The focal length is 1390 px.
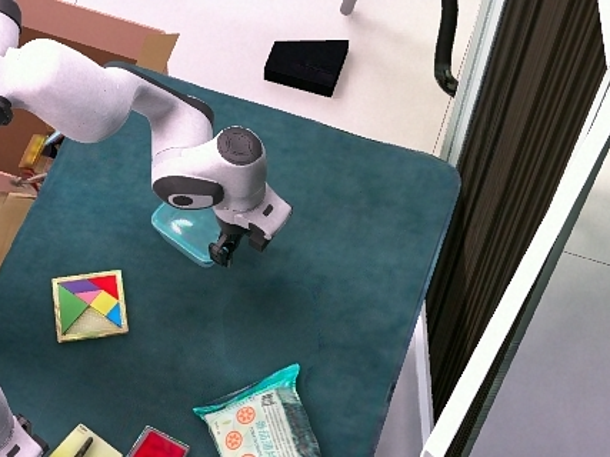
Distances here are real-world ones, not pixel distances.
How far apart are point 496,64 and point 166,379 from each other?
2.460 ft

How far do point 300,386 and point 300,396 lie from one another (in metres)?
0.02

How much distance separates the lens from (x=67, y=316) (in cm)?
235.8

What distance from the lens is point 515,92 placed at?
2075 mm

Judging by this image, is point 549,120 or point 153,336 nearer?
point 549,120

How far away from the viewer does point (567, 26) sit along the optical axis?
1741 millimetres

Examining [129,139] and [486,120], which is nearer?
[486,120]

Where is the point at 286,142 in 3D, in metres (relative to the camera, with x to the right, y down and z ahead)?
(-0.034, -0.159, 2.553)

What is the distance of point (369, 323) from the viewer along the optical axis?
2387 mm

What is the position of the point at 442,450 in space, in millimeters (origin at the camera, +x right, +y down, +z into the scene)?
(124, 200, 1255)

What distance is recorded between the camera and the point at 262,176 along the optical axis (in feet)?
7.04

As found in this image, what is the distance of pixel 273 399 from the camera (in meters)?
2.27

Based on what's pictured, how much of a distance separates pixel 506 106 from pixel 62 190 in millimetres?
828

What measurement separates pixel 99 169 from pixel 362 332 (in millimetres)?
564

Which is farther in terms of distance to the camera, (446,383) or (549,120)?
(446,383)

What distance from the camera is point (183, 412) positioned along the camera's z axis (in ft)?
7.53

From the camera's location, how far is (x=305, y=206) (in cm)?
249.0
